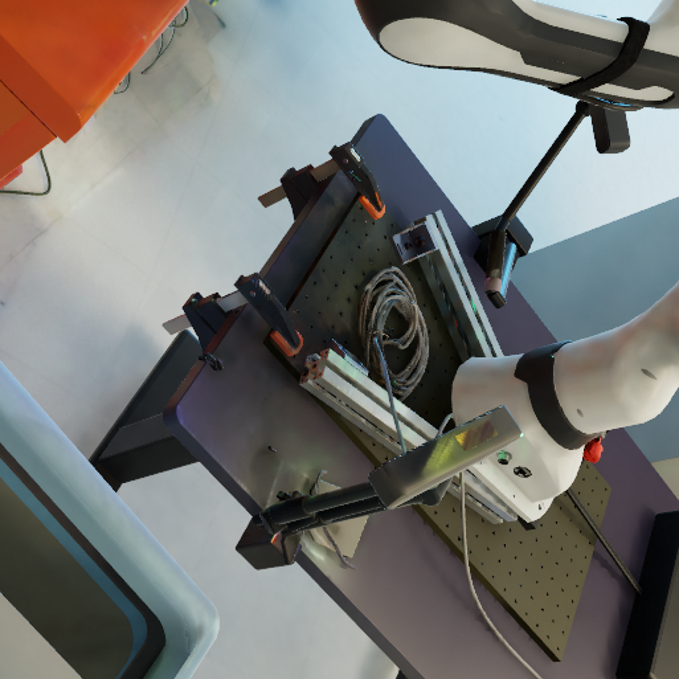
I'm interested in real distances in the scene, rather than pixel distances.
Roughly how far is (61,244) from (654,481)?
111.2 cm

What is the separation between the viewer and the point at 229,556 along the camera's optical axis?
205.6 cm

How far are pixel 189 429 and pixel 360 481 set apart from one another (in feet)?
0.83

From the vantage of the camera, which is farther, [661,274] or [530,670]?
[661,274]

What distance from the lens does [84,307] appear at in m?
1.97

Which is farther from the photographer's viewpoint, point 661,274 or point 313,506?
point 661,274

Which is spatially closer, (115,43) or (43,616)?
(115,43)

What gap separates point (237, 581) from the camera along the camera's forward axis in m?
2.05

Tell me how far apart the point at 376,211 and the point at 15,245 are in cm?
79.8

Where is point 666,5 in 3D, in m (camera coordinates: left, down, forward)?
(-0.222, -0.227, 0.744)

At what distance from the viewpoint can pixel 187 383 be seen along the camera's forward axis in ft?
3.78

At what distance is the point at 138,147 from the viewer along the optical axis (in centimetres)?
215.6

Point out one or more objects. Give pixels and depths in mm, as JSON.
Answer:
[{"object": "bar clamp", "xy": [302, 183], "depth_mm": 1419}]

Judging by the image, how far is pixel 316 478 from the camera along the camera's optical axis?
1.22m

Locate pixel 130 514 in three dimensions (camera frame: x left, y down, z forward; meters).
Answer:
(0.180, 0.150, 0.922)

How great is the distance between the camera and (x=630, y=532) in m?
1.67

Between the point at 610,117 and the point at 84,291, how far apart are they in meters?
1.05

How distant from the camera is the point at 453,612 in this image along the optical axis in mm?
1340
